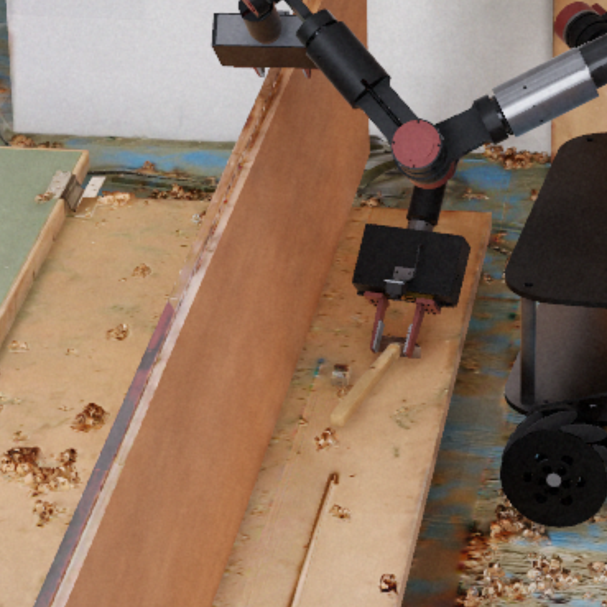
<question>Find the difference in distance from the camera, point (357, 181) versus point (530, 428). (Unit: m) Answer in a sentence.</question>
<answer>The additional distance from the camera to point (357, 181), beyond point (530, 428), is 0.67 m.</answer>
<question>Estimate the distance between the camera and point (606, 79). (Unit: m) Answer in a sentence.</question>
<answer>Point (606, 79) is at a depth of 4.00 m.</answer>
<question>Can you tell how far point (328, 147) is from the camera? (Unit: m) Answer in a sentence.</question>
<answer>Along the camera's viewing axis, point (328, 147) is 4.68 m out.</answer>
